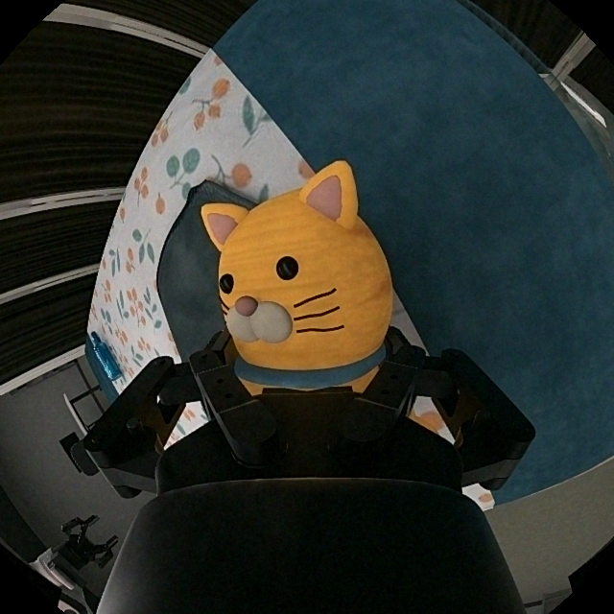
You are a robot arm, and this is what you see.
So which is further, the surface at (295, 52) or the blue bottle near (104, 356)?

That's the blue bottle near (104, 356).

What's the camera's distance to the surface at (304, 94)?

That's 19.0 cm.

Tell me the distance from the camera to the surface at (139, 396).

The camera is 7.8 cm from the surface at (139, 396).

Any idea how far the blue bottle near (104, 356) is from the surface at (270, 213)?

approx 70.4 cm

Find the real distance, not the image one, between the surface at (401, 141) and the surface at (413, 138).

It's about 1.0 cm.

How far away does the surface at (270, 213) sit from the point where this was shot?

Roughly 11.4 cm.

